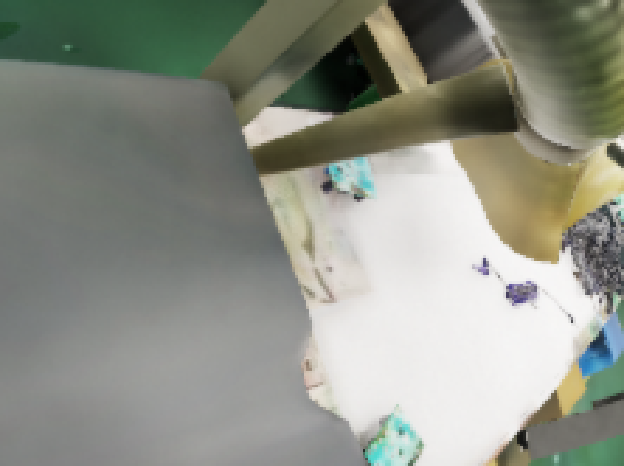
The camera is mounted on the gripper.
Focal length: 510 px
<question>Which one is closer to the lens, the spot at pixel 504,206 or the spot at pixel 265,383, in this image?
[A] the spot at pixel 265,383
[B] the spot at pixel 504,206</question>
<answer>A</answer>
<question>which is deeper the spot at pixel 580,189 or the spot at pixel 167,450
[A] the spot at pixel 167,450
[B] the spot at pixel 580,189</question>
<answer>B</answer>
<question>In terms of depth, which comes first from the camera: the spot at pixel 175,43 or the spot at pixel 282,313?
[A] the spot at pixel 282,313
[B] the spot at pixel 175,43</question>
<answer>A</answer>
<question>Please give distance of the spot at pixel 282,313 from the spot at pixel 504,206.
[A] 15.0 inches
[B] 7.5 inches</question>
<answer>B</answer>
